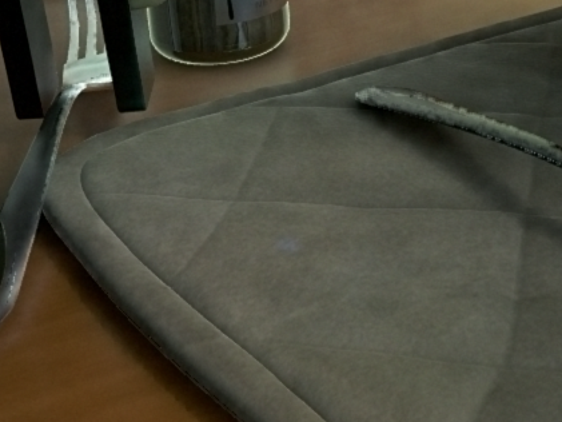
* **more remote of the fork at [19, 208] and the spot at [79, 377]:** the fork at [19, 208]
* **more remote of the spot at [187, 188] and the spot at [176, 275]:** the spot at [187, 188]
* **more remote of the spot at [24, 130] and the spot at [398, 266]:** the spot at [24, 130]
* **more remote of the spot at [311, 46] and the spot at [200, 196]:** the spot at [311, 46]
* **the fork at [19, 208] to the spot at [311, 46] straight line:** 5.2 inches
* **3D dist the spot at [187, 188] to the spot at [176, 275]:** 1.4 inches
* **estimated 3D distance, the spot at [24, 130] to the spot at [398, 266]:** 5.2 inches
